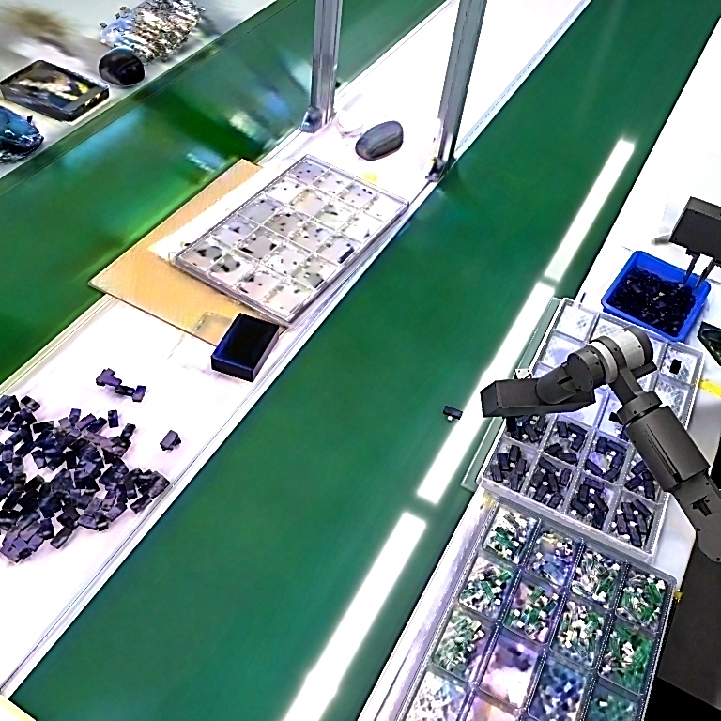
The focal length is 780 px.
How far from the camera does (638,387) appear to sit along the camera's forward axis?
3.352 feet

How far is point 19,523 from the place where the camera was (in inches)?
46.10

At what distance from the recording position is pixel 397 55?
225.6 cm

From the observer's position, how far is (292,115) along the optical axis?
2.00m

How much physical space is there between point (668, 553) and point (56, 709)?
938mm

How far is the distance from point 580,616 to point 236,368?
2.281ft

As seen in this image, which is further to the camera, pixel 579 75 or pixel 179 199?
pixel 579 75

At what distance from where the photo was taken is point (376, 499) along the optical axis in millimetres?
1274

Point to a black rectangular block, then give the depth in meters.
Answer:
[239,340], 1.415 meters

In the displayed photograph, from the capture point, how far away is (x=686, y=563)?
124.7 cm

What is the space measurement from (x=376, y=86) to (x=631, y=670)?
1.61 meters

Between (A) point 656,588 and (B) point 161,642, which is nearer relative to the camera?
(B) point 161,642

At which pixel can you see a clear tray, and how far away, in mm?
[585, 689], 1071 mm

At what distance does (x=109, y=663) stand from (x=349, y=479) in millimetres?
454

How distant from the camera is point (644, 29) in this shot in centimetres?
254.4

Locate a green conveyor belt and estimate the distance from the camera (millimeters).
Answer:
(346, 438), 1348 millimeters

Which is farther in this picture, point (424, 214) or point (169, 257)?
point (424, 214)

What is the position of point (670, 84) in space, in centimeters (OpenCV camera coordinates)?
(92.2, -81.9, 231.1)

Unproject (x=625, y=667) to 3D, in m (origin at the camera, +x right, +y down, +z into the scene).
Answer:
(0.374, 0.432, 1.097)

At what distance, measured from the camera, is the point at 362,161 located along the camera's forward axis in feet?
6.20
